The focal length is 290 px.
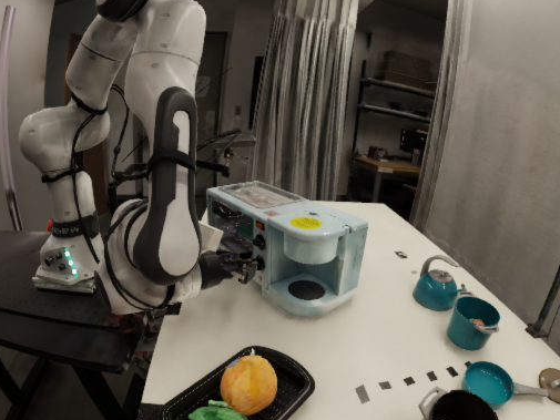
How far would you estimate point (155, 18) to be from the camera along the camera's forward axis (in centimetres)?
34.0

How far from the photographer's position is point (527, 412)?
301mm

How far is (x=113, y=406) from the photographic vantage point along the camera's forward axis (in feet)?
2.73

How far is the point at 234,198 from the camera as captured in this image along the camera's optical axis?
0.76m

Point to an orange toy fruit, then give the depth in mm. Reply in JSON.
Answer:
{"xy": [245, 385], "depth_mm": 358}

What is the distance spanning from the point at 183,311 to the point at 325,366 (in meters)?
0.34

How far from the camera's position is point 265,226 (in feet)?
2.06

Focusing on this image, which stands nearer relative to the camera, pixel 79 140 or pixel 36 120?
pixel 36 120

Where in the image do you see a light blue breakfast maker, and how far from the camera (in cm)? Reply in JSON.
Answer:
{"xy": [315, 269], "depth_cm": 70.9}

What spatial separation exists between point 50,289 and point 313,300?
677 millimetres

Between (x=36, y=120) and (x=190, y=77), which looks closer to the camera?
(x=190, y=77)

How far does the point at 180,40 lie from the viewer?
1.158 feet

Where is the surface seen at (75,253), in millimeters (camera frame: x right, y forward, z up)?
(-477, 568, -81)

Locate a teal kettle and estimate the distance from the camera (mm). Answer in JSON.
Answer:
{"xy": [431, 293], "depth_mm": 636}

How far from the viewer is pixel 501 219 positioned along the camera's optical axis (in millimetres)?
962

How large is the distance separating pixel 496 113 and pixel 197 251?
128.8 cm

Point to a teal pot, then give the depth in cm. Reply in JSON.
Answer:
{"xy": [476, 337], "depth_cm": 46.6}

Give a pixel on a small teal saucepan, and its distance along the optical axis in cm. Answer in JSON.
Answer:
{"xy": [477, 375], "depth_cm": 41.5}

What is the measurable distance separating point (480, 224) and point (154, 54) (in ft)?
4.35

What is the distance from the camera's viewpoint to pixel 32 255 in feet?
2.47

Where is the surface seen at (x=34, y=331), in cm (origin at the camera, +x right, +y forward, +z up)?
(-57.2, 46.8, -24.1)

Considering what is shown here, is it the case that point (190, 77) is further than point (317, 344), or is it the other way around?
point (317, 344)
